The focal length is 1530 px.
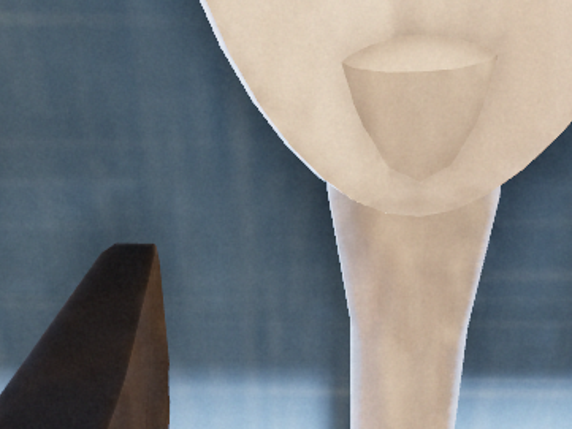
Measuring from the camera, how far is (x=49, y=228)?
0.113m

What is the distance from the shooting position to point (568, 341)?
124mm

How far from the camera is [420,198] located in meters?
0.090

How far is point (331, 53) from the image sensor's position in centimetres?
8.5

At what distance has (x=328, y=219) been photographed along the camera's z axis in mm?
111

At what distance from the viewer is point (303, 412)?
0.438ft

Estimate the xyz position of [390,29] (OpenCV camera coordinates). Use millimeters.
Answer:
(6, -10, 86)

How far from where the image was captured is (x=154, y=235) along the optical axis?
0.113 metres

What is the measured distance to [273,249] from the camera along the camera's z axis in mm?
114

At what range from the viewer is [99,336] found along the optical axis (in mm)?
83

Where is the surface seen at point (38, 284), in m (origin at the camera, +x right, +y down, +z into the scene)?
(-0.019, 0.005, 0.118)
